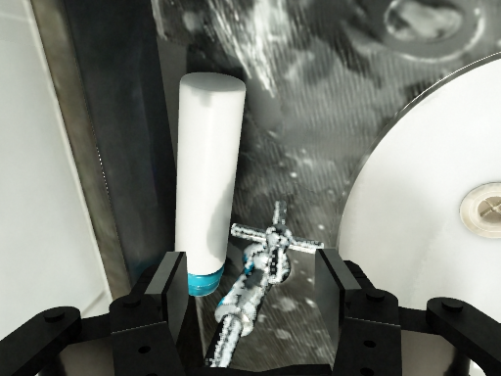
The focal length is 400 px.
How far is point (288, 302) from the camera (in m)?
0.329
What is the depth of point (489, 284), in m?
0.377
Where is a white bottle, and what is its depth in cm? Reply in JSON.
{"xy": [221, 130], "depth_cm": 23.6}
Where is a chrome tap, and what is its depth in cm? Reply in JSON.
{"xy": [240, 304], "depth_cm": 25.7}
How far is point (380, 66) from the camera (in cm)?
22.1
